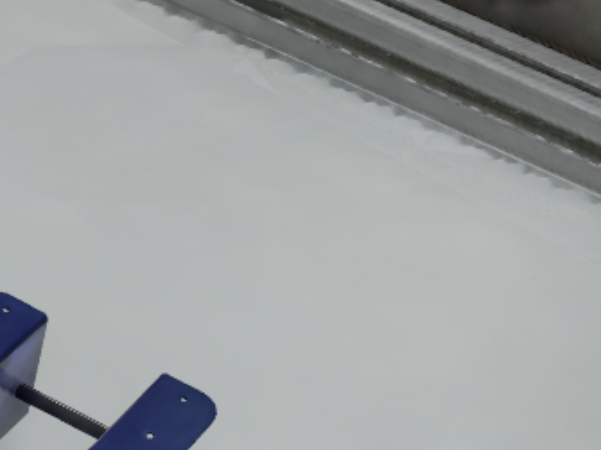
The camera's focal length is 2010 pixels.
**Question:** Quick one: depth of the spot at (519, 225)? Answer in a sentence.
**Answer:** The camera depth at the spot at (519, 225) is 900 mm.

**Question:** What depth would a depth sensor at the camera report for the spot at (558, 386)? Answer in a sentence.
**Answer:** Measured from the camera, the spot at (558, 386) is 817 mm away.

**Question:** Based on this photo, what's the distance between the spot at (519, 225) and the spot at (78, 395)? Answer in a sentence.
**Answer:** Taking depth into account, the spot at (519, 225) and the spot at (78, 395) are 242 mm apart.

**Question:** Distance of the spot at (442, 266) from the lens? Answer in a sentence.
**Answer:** Looking through the camera, the spot at (442, 266) is about 864 mm away.

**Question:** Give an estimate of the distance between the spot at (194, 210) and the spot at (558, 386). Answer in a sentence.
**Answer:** Measured in 3D, the distance from the spot at (194, 210) to the spot at (558, 386) is 167 mm.

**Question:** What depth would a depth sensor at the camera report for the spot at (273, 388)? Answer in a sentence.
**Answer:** The range from the camera to the spot at (273, 388) is 777 mm.

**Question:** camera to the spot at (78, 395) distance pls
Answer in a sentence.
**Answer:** The image puts the spot at (78, 395) at a depth of 749 mm.

